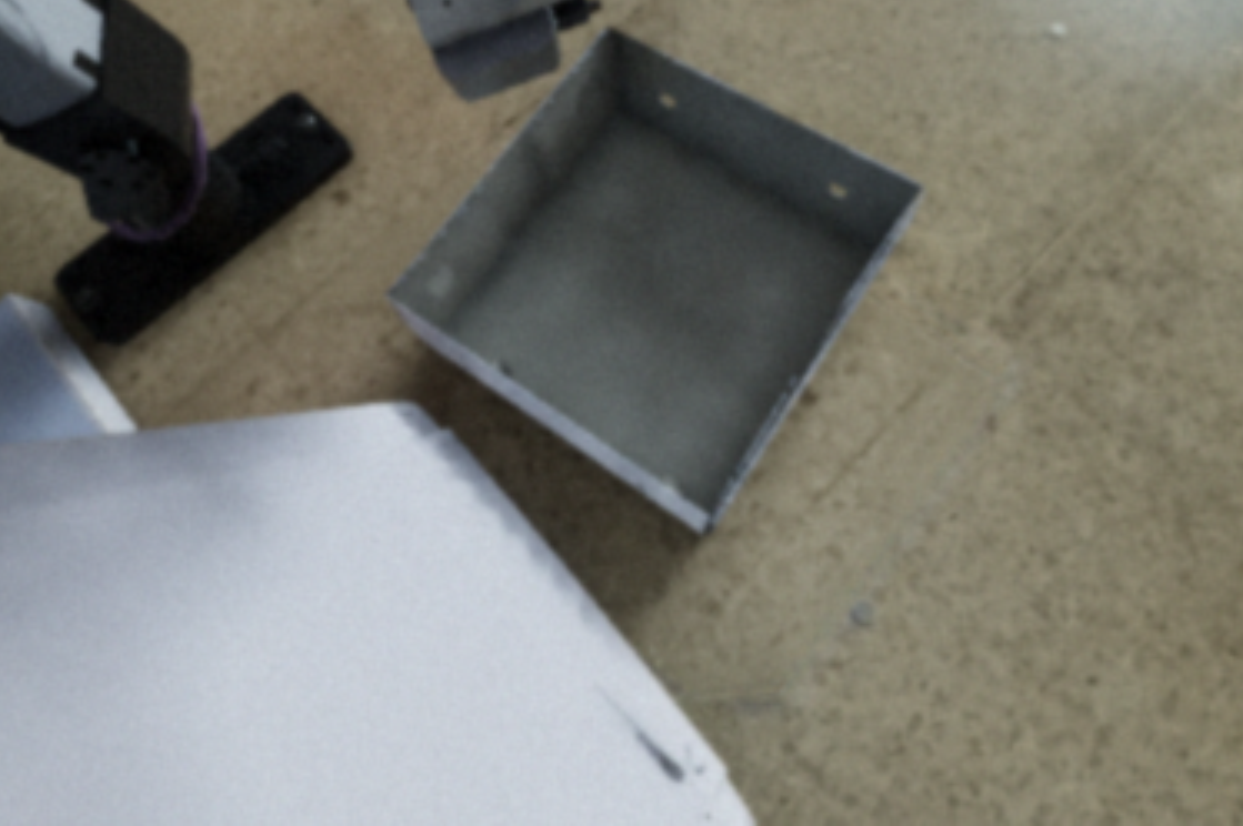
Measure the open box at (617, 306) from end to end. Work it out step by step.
True size ≈ 21.1 cm
Endpoints: (543, 423), (750, 100)
Size in pixels = √((750 − 543)² + (423 − 100)²) = 384 px
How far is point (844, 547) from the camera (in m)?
0.39
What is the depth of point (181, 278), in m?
0.46
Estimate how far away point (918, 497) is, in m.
0.40
